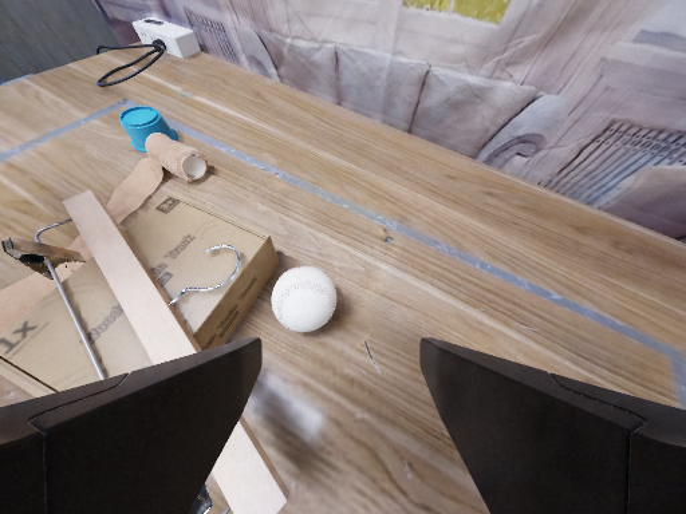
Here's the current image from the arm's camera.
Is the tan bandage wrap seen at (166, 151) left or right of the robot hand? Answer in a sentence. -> Relative to the end effector, the tan bandage wrap seen at (166, 151) falls on the left.
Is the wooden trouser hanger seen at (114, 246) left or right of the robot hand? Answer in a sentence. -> Relative to the end effector, the wooden trouser hanger seen at (114, 246) falls on the left.
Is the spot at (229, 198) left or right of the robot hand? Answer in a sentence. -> Relative to the end effector, the spot at (229, 198) falls on the left.
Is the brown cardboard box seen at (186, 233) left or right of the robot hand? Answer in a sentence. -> Relative to the end effector, the brown cardboard box seen at (186, 233) falls on the left.
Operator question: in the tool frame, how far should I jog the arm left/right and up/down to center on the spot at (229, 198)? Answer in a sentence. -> To line the gripper up with the spot at (229, 198) in its own frame, it should move 18.5 cm to the left and 12.2 cm up.
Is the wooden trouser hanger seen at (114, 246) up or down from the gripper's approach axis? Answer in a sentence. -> For pointing at the wooden trouser hanger seen at (114, 246), the required vertical shift in the gripper's own frame is up.
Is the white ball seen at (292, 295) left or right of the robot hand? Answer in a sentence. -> Relative to the end effector, the white ball seen at (292, 295) falls on the left.
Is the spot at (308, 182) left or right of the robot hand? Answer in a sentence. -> Relative to the end effector, the spot at (308, 182) falls on the left.
